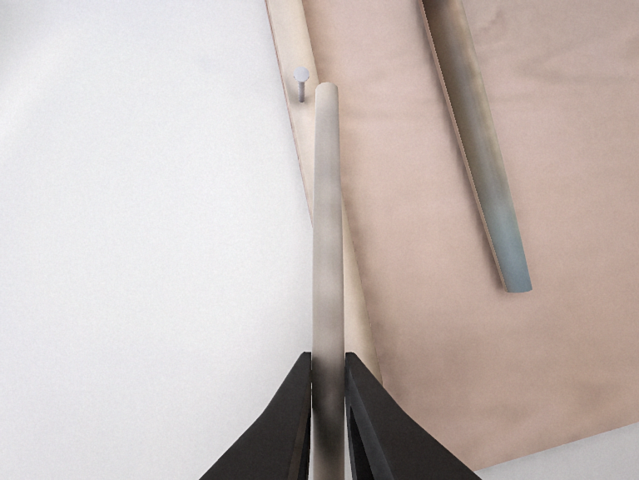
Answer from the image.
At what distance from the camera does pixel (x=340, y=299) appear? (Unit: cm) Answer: The depth is 7.7 centimeters.
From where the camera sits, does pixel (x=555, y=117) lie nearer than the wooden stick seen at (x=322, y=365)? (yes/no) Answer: no
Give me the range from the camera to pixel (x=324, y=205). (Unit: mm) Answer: It's about 78 millimeters away.
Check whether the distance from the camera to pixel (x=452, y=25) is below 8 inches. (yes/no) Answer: yes
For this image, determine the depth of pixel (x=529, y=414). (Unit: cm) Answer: Estimated at 14.7 centimeters.
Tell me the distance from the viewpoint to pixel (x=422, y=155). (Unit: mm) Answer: Maybe 153 millimeters.
